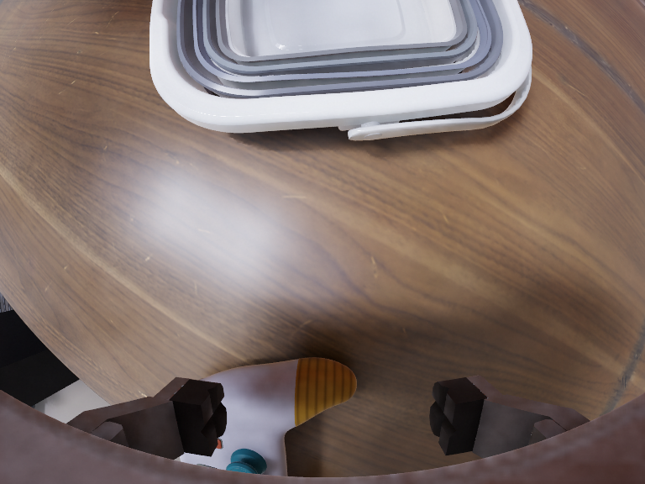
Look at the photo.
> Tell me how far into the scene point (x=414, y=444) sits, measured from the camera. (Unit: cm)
Around 17.8 centimeters.
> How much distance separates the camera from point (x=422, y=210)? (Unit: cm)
Around 17.7 centimeters.
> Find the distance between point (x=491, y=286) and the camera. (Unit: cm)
Around 17.6 centimeters.
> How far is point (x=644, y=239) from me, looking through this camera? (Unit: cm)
Around 17.2 centimeters.
